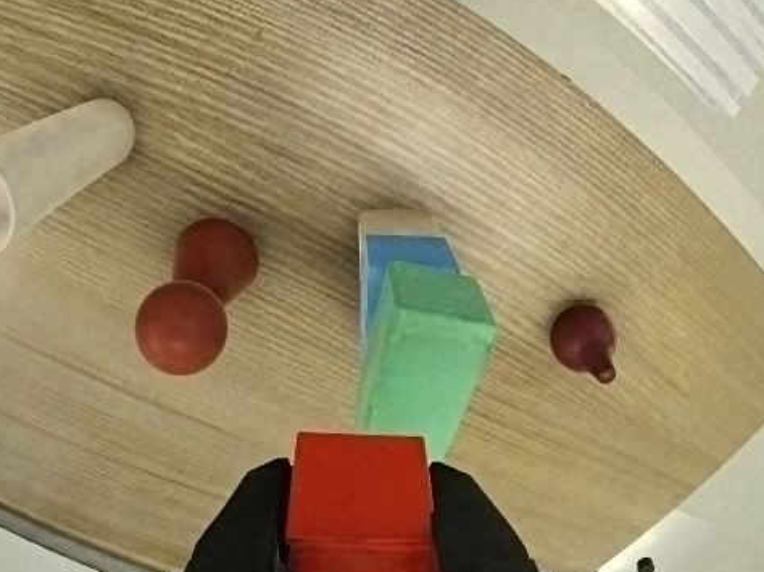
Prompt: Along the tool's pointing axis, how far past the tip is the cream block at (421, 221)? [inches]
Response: Approximately 3.7 inches.

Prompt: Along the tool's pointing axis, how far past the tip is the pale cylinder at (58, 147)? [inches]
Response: Approximately 1.5 inches.

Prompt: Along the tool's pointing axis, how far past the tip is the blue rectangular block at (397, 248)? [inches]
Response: Approximately 2.6 inches.

